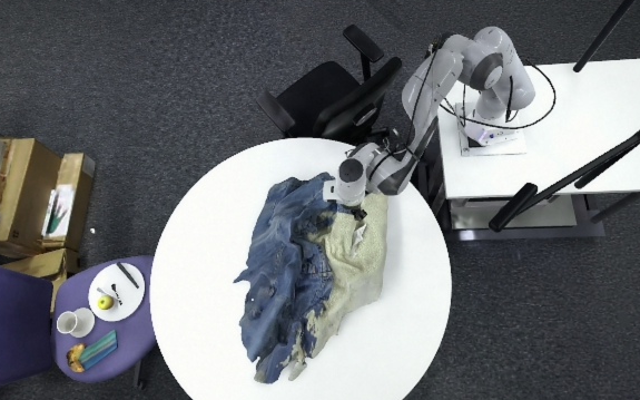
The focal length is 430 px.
The z-distance from the camera to the plate located at x=110, y=277 is 6.4 ft.
Between the black office chair located at x=335, y=111 and the purple chair located at x=6, y=331, the distance is 5.1 ft.
Taking depth into account, the surface at x=224, y=257 and the surface at x=519, y=263 are 5.3 ft apart.
Seen from the camera, the striped cloth located at x=87, y=354 lies at a depth of 6.0 ft.
The range from the camera to the jacket located at x=309, y=264 is 5.4 ft.
Of the surface at x=521, y=390 and the purple chair located at x=6, y=331, the one nearer the lens is the purple chair located at x=6, y=331.
The distance from the camera to the black office chair located at x=335, y=111 is 5.5 ft.
From the camera's viewpoint, the closer of the surface at x=189, y=305 and the surface at x=315, y=94 is the surface at x=189, y=305.
